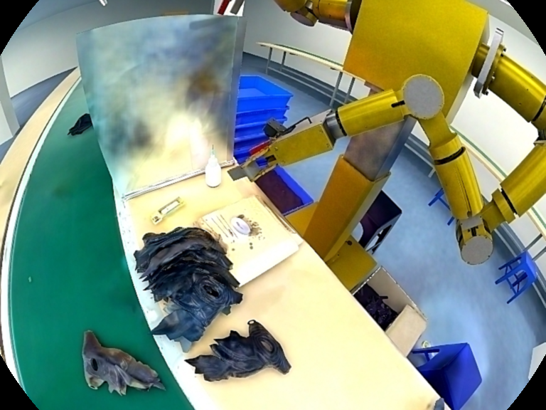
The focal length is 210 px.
**Question:** Tell me how far it is between the blue stacking tray at (247, 114) and the large upright mottled panel at (147, 113).
**Answer:** 34 inches

**Question:** How much distance lies between the board at (247, 249) and the small flat rectangular block at (175, 204), point to point?
**Answer:** 8 inches

**Question:** Which is the more distant of the point at (290, 149) and the board at (247, 249)?
**Answer:** The board at (247, 249)

